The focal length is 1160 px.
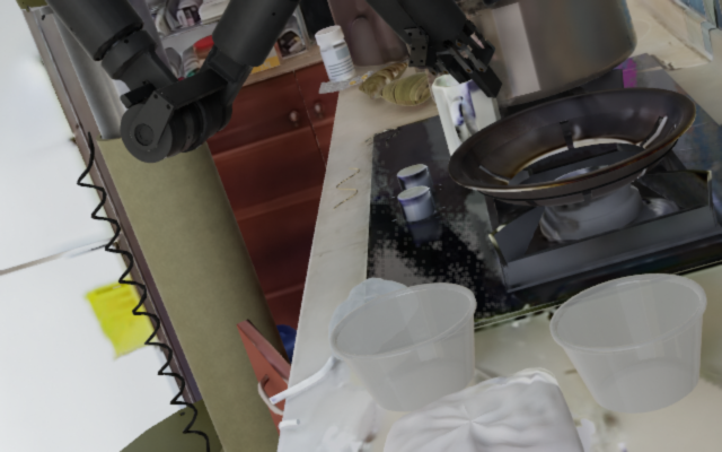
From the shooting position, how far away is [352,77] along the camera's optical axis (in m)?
2.300

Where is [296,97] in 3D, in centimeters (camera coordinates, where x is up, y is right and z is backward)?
(29.8, -15.1, -269.7)

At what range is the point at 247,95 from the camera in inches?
106.22

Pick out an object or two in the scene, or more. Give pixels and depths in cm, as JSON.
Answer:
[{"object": "white pill bottle", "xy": [336, 72], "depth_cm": 228.9}, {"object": "clear tub", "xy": [415, 344], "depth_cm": 96.6}, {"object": "pan support", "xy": [521, 260], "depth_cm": 113.8}]

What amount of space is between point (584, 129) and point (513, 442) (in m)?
0.539

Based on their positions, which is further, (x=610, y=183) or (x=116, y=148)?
(x=116, y=148)

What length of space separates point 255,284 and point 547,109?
704mm

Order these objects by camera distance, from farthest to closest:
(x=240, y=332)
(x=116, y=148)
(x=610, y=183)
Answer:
(x=116, y=148)
(x=240, y=332)
(x=610, y=183)

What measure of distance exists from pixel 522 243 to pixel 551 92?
1.267 ft

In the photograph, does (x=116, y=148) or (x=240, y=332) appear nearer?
(x=240, y=332)

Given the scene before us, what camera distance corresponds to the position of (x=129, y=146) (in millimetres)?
1254

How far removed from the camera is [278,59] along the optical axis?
104.81 inches

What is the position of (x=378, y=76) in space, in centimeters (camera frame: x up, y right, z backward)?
(26.7, 3.1, -207.0)

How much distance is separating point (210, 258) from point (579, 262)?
790 millimetres

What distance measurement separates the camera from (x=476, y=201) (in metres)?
1.412

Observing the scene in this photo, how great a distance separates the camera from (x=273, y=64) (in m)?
2.667

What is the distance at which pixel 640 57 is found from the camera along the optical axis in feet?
5.835

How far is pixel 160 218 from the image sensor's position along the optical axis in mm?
1759
